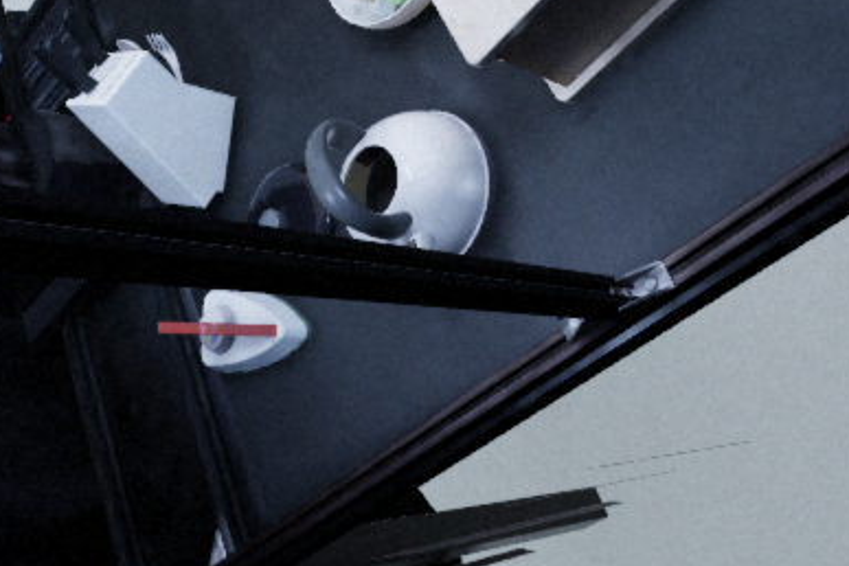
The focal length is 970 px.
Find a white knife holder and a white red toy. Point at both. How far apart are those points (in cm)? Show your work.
White knife holder: at (156, 145), depth ≈ 84.5 cm
White red toy: at (238, 345), depth ≈ 83.8 cm
Gap in the image plane ≈ 18.8 cm
Depth gap = 84.5 − 83.8 = 0.7 cm
Straight-line distance = √(gap in the image plane² + depth gap²) = √(18.8² + 0.7²) = 18.8 cm
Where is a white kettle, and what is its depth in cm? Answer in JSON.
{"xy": [402, 183], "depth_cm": 66.2}
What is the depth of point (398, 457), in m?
0.72
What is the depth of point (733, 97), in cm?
58.0
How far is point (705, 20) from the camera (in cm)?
59.5
